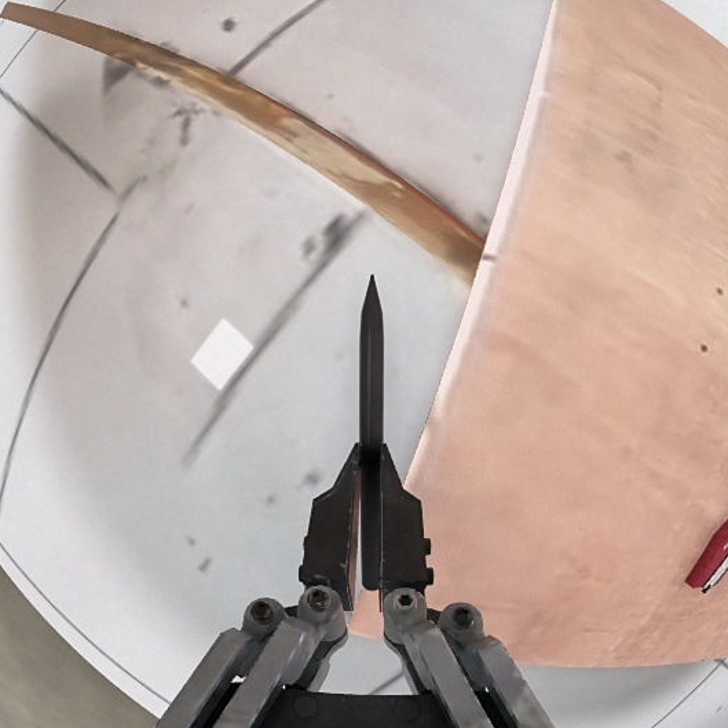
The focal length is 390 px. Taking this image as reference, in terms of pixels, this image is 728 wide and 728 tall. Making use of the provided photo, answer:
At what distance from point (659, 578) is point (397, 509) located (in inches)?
8.41

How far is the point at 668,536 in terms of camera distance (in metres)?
0.169

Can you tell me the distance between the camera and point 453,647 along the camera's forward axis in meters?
0.069

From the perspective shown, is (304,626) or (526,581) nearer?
(304,626)

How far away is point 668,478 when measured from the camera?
0.167 metres

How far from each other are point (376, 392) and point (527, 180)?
130 millimetres

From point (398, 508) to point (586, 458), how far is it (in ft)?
0.407

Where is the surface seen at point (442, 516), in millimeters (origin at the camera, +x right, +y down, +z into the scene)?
(38, 74, 176)

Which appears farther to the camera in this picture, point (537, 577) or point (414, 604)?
point (537, 577)

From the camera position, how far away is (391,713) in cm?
5.3

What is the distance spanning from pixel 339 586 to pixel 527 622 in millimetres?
165

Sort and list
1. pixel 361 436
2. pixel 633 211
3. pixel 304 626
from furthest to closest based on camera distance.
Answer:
pixel 633 211
pixel 361 436
pixel 304 626

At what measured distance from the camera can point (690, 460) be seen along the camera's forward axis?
0.166m

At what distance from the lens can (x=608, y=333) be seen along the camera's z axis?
167mm

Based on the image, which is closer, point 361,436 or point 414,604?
point 414,604

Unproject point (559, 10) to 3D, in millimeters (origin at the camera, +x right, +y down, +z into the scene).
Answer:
(122, -236, 157)

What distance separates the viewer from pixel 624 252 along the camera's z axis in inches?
6.48

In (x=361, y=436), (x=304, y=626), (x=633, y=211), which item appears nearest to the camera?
(x=304, y=626)

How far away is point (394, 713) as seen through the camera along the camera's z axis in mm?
53

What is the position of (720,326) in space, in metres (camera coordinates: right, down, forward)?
(0.210, -0.025, 0.161)

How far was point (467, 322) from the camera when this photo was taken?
0.563 feet

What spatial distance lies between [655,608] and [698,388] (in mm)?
151

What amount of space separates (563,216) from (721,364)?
13.5 centimetres
